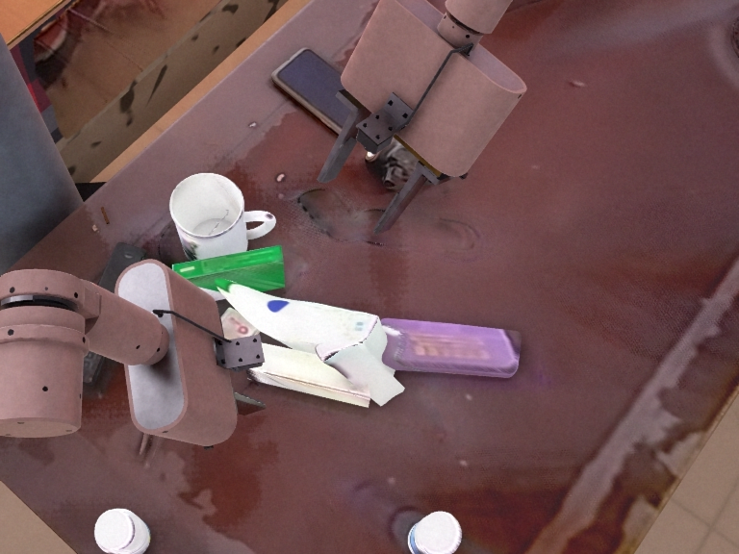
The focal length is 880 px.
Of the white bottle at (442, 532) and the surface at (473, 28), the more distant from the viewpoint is the white bottle at (442, 532).
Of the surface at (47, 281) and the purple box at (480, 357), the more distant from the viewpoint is the purple box at (480, 357).
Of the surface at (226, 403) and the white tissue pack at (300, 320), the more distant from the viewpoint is the white tissue pack at (300, 320).
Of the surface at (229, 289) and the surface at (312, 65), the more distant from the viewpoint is the surface at (312, 65).
